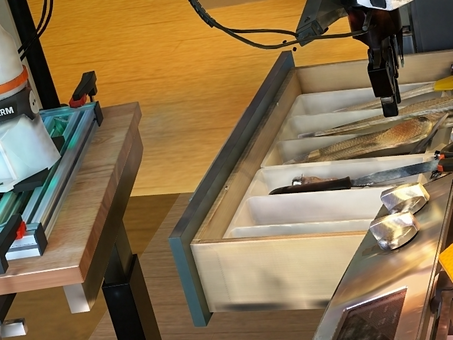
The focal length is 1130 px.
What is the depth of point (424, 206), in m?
1.362
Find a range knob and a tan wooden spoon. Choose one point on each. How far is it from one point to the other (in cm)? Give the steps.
Range knob: at (399, 199), depth: about 137.3 cm
Tan wooden spoon: at (416, 131), depth: about 182.0 cm
Difference across the image: about 13.6 cm
Depth difference = 182.0 - 137.3 = 44.7 cm
Straight-line distance = sqrt(difference across the image^2 + depth difference^2) = sqrt(13.6^2 + 44.7^2) = 46.7 cm
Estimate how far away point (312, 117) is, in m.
2.002
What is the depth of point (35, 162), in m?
1.854
